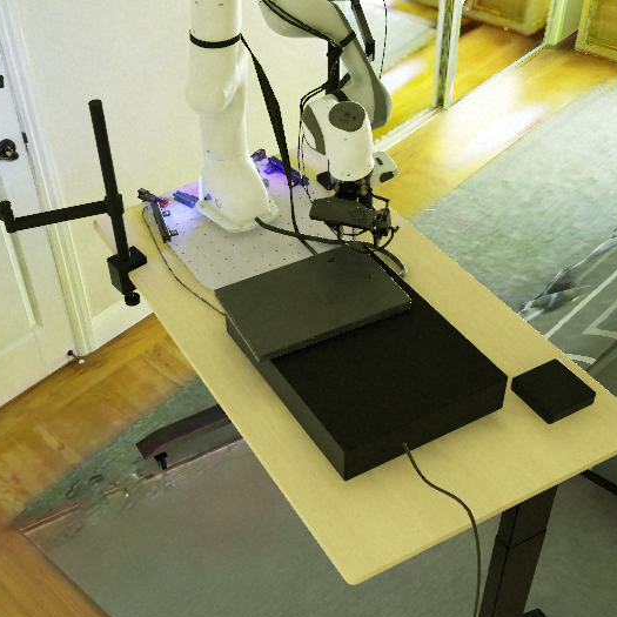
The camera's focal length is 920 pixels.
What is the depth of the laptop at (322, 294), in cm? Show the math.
Physical size ≈ 34.3 cm
Endpoints: (235, 327), (385, 272)
Size in pixels = √((385 - 235)² + (327 - 272)²) = 160 px
Depth = focal length · physical size / size in pixels = 920 · 34.3 / 160 = 197.2 cm
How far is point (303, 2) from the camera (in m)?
1.727
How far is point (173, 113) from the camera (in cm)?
304.3
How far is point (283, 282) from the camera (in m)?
1.924
